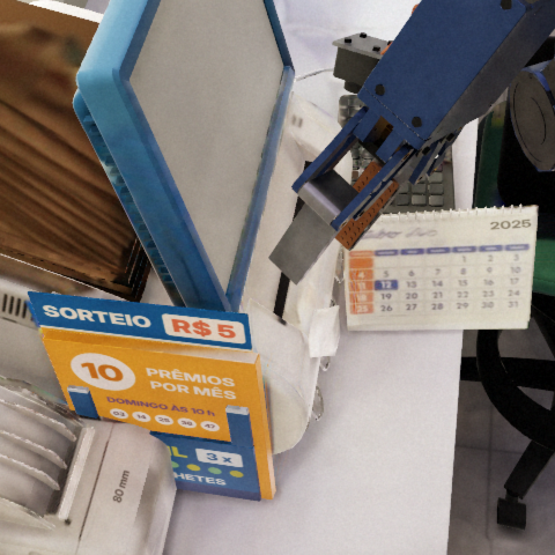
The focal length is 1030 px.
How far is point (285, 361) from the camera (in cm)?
90.3
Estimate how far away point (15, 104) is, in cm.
96.0
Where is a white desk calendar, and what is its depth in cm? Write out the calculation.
Location: (491, 268)
Opposite edges: (343, 269), (534, 266)
Span in pixels = √((534 − 343)² + (269 − 266)²) = 191 px
Actual span ≈ 19.8 cm
Distance from the camera = focal length × actual span ÷ span in pixels = 1030 × 19.8 ÷ 191 = 106.8 cm
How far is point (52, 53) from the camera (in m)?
1.009
